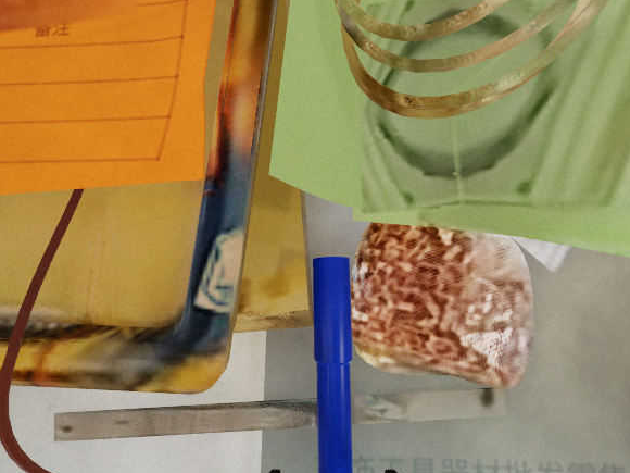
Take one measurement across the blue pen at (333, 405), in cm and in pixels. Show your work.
Real size ≈ 1.1 cm
Opposite edges: (317, 406), (350, 405)
Apparent size = sqrt((350 - 317)^2 + (406 - 405)^2) = 33 px
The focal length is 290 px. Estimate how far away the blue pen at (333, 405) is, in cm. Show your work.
Distance = focal length * real size / apparent size = 290 * 1.1 / 33 = 9.7 cm
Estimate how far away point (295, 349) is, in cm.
11.2
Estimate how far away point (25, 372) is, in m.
0.05
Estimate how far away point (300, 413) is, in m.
0.11
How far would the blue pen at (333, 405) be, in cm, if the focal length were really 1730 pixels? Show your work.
Distance = focal length * real size / apparent size = 1730 * 1.1 / 33 = 57.7 cm
